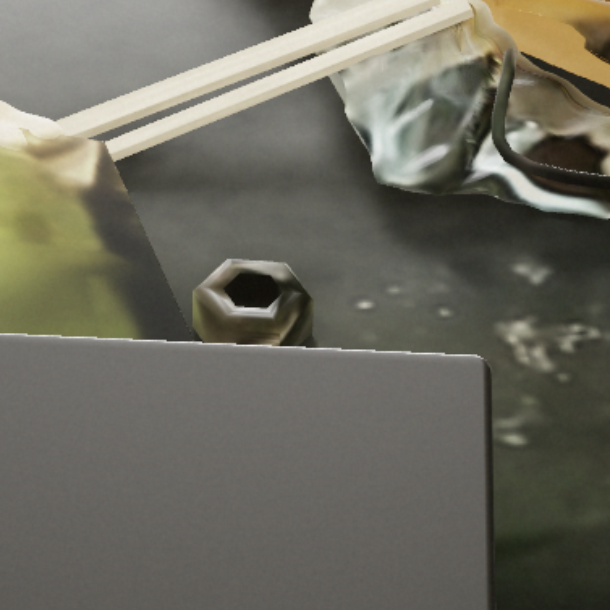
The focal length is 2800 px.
Operator: Give an estimate of the distance between the point at [261, 576] and the cream stick at [351, 23]. Measure in centimetres. Digits only.
Robot: 47.5
Operator: Is the cream stick at [351, 23] farther from the camera than the point at [470, 491], or is it the other way around?
Robot: cream stick at [351, 23]
Operator: Compute the depth of the point at [298, 31] in camera coordinates. Measure in centimetres. Digits only.
Robot: 121.3
Operator: camera distance: the point at [261, 576] less than the point at [206, 330]?
Robot: Yes.
Operator: How far into the scene is the point at [419, 180], counting from the camera? Measure in centimetres. Digits only.
Robot: 116.9
Operator: Where along the depth axis is the point at [160, 138], counting from the camera? Measure in centimetres. Digits only.
Robot: 119.3
Operator: In the actual world, the point at [206, 330] is how far from the point at [160, 138]? Measure in centimetres. Digits only.
Robot: 11.6
Operator: Along the viewing direction, how far away is the point at [253, 275]? Measure in centimetres. Digits only.
Robot: 112.2
